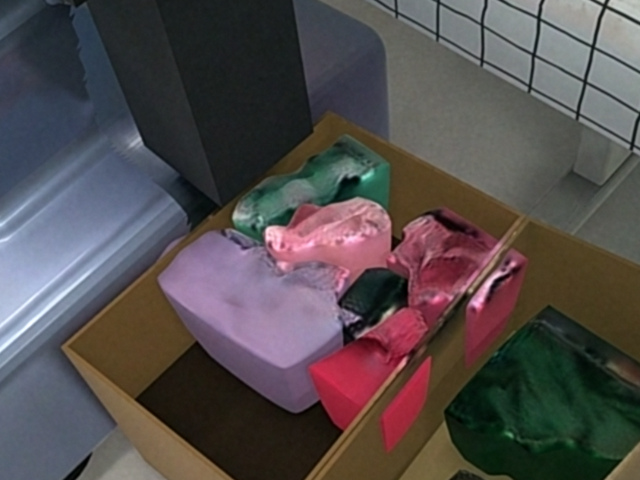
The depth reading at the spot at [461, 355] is 97.2 cm.
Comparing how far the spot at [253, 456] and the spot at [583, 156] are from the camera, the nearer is the spot at [253, 456].
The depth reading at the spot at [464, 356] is 98.6 cm.
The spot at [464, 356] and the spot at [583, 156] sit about 44.9 cm from each other.
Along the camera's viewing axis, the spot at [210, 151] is 87.6 cm out.
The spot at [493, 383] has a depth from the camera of 90.1 cm.
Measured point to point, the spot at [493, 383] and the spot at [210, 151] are 37.1 cm apart.
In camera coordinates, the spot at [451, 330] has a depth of 88.9 cm.
